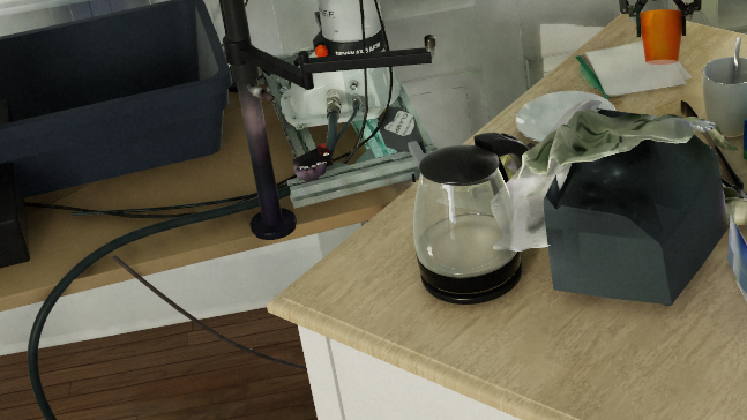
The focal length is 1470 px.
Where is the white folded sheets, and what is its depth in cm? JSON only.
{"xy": [629, 64], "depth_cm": 267.0}
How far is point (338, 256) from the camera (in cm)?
229.2
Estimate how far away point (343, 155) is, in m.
2.630
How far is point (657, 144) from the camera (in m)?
2.100
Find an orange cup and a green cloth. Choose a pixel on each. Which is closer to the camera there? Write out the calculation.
Orange cup: pixel (660, 44), depth ≈ 251.7 cm
Green cloth: pixel (595, 142), depth ≈ 204.4 cm
Depths: 204.4 < 251.7
Closer: green cloth
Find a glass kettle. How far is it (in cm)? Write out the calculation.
Position in the image: (462, 226)
Edges: (462, 294), (475, 135)
Span in pixels = √((475 - 462)² + (294 - 135)²) = 160 px
Actual span ≈ 23.2 cm
Distance from the camera = focal length × actual span / span in pixels = 1470 × 23.2 / 160 = 213.2 cm
